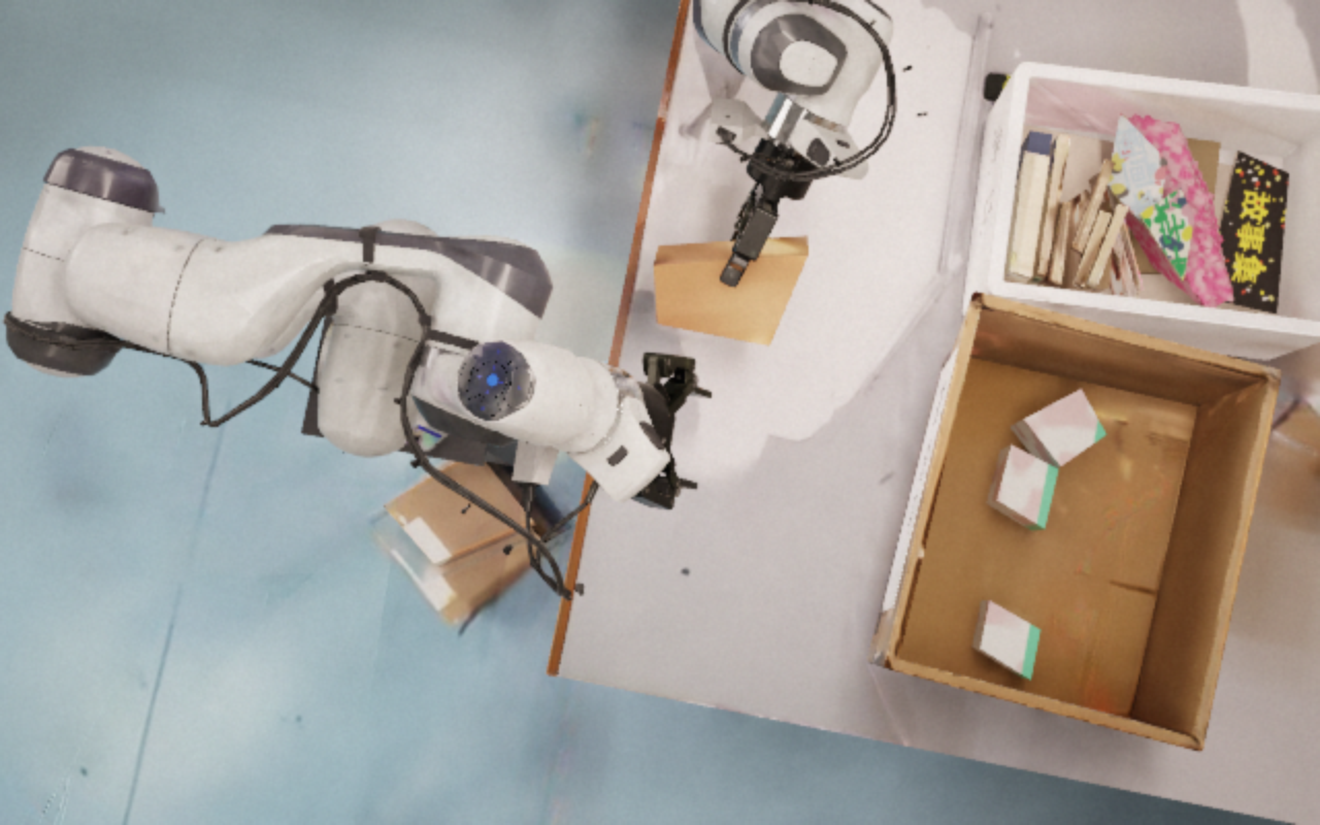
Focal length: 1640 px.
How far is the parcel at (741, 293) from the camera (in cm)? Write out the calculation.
Real size ≈ 15.8 cm
Opposite edges: (656, 298), (793, 290)
Apparent size = √((793 − 656)² + (298 − 290)²) = 137 px
Depth = focal length × real size / apparent size = 1640 × 15.8 / 137 = 189.1 cm
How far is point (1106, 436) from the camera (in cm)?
202.8
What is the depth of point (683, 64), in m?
2.117
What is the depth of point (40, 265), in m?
1.495
